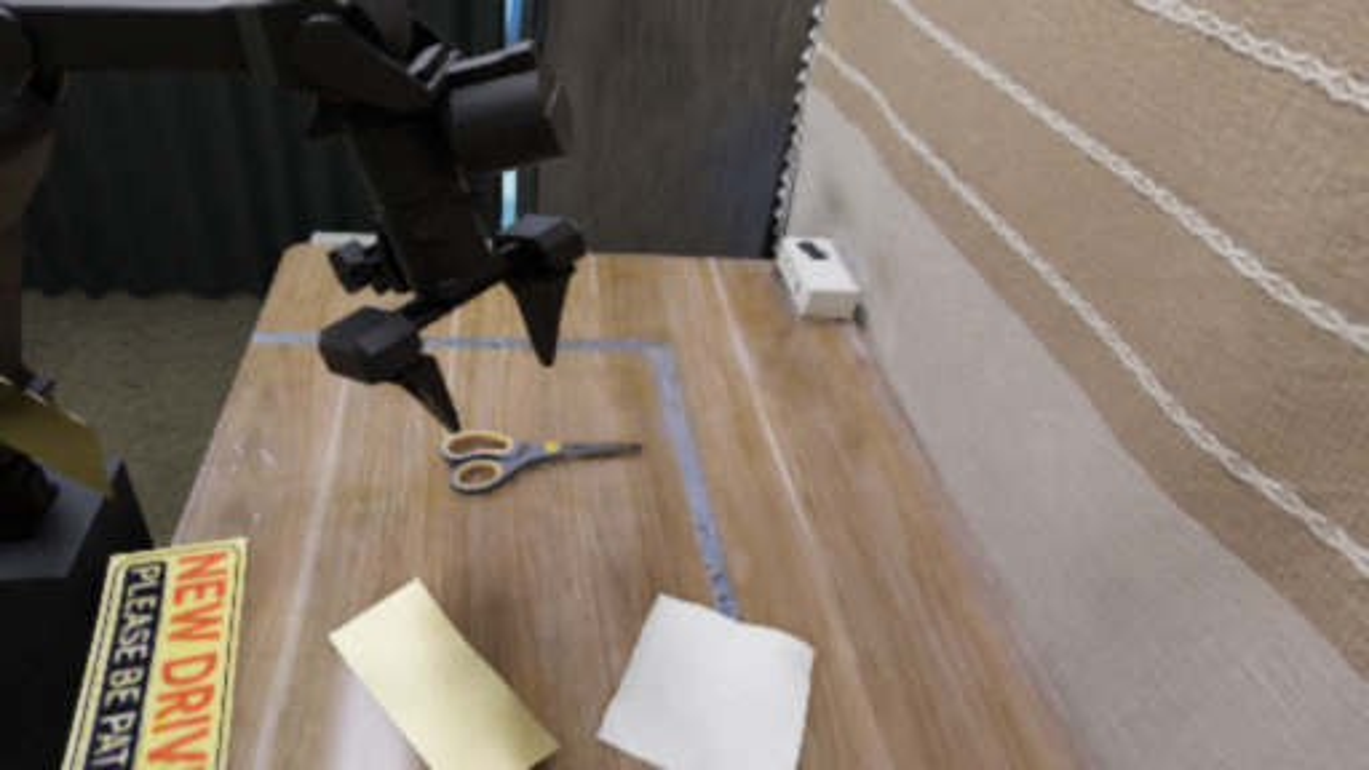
Which is closest to the camera between the gold rectangular sheet at 469,699 and the grey scissors at 520,455? Answer in a sentence. It's the gold rectangular sheet.
What's the spatial distance between the white tissue at 688,659 and the yellow new driver sticker at 151,707 in inches? Answer in a sentence. My estimate is 15.6 inches.
How far into the scene is the yellow new driver sticker, counting from the camera in inches? Tell me briefly. Estimated at 24.7 inches.
Teleop here, how wide is the small white box so I can set the jaws in inches? Tell me briefly. 3.3 inches wide.
